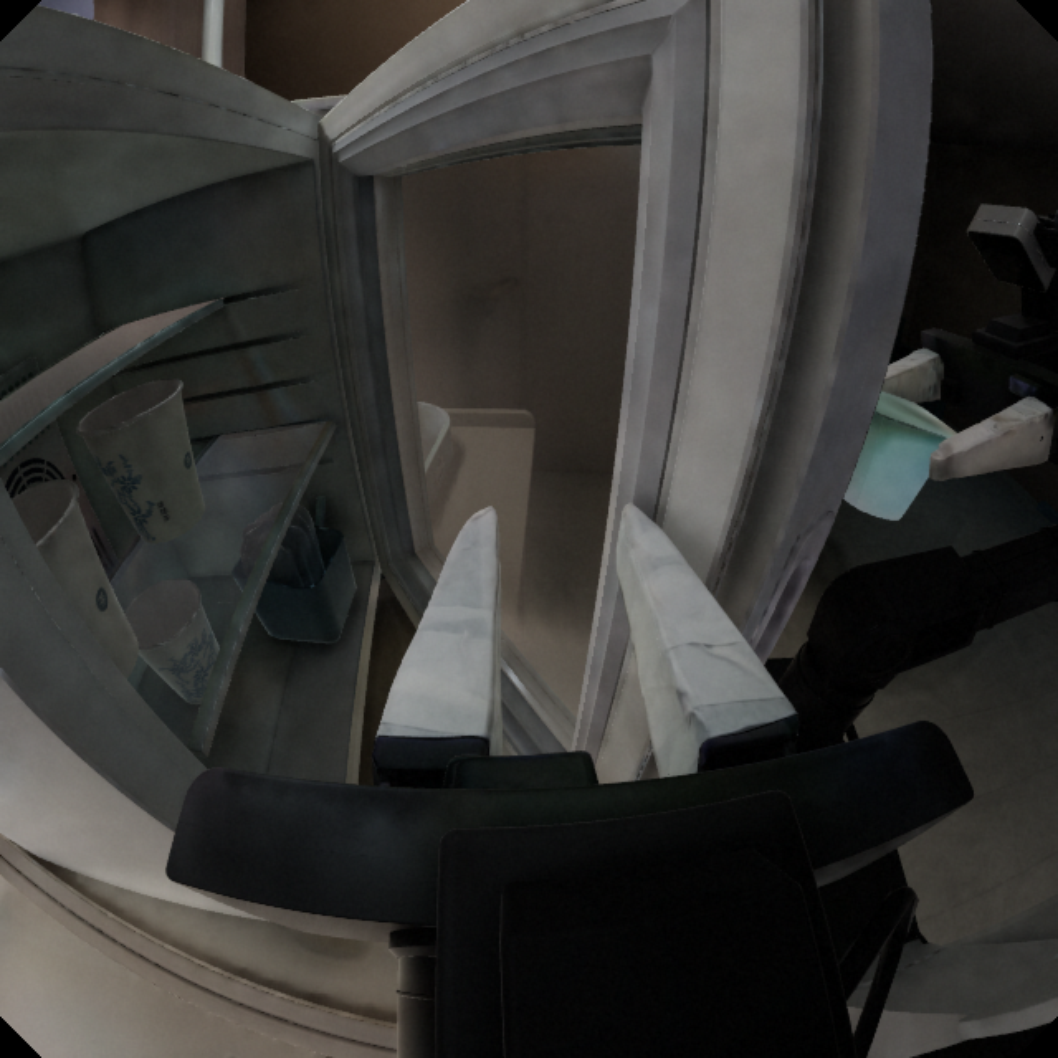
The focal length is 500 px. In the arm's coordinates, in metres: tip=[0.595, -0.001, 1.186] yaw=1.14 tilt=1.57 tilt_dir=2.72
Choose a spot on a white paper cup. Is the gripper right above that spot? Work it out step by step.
White paper cup: at (161, 501)
Going straight down, the gripper lands at: (527, 943)
Gap right in the image ≈ -0.222 m
Gap up in the image ≈ 0.108 m
Image right, in the arm's axes = (cos(yaw), sin(yaw)) = (cos(1.14), sin(1.14)) = (0.418, 0.909)
Image up, in the arm's axes = (-sin(yaw), cos(yaw)) = (-0.909, 0.418)
Move = gap right × image right + gap up × image up = -0.222 × (0.418, 0.909) + 0.108 × (-0.909, 0.418) = (-0.191, -0.157) m
Target = tip + move = (0.595, -0.001) + (-0.191, -0.157) = (0.404, -0.158) m
Length of the move = √((-0.191)² + (-0.157)²) = 0.247 m
Lined up (within 0.02 m)? 0.247 ≥ 0.02, so no
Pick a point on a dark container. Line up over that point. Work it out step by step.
Dark container: at (303, 624)
Going straight down, the gripper lands at: (527, 943)
Gap right in the image ≈ -0.182 m
Gap up in the image ≈ 0.154 m
Image right, in the arm's axes = (cos(yaw), sin(yaw)) = (cos(1.14), sin(1.14)) = (0.418, 0.909)
Image up, in the arm's axes = (-sin(yaw), cos(yaw)) = (-0.909, 0.418)
Move = gap right × image right + gap up × image up = -0.182 × (0.418, 0.909) + 0.154 × (-0.909, 0.418) = (-0.216, -0.101) m
Target = tip + move = (0.595, -0.001) + (-0.216, -0.101) = (0.379, -0.102) m
Length of the move = √((-0.216)² + (-0.101)²) = 0.238 m
Lined up already (within 0.02 m)? 0.238 ≥ 0.02, so no
